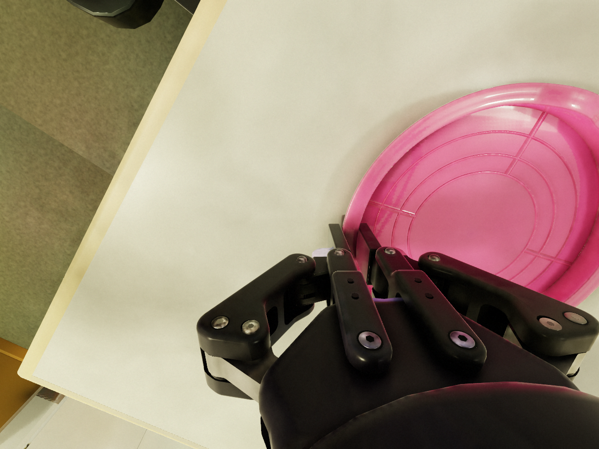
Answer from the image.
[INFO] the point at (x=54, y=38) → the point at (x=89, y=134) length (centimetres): 27
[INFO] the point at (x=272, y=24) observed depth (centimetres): 14
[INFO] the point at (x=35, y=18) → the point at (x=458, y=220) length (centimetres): 119
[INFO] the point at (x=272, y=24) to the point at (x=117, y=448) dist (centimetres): 177
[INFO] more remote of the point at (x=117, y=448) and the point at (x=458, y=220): point at (x=117, y=448)
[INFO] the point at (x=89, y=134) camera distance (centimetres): 88
